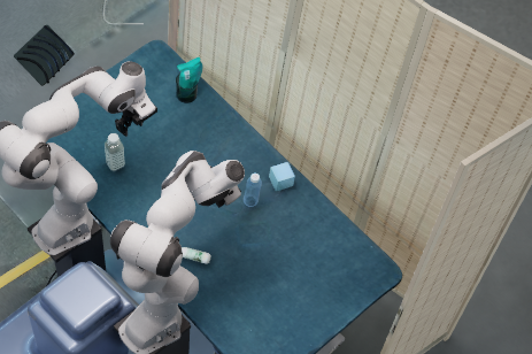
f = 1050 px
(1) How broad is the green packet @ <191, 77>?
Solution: approx. 0.09 meters
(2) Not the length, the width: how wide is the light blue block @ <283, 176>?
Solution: approx. 0.09 meters
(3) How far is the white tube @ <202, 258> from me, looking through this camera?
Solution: approx. 3.75 meters
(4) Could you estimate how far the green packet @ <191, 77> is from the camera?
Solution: approx. 4.04 meters
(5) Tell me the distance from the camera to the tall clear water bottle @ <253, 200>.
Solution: approx. 3.88 meters
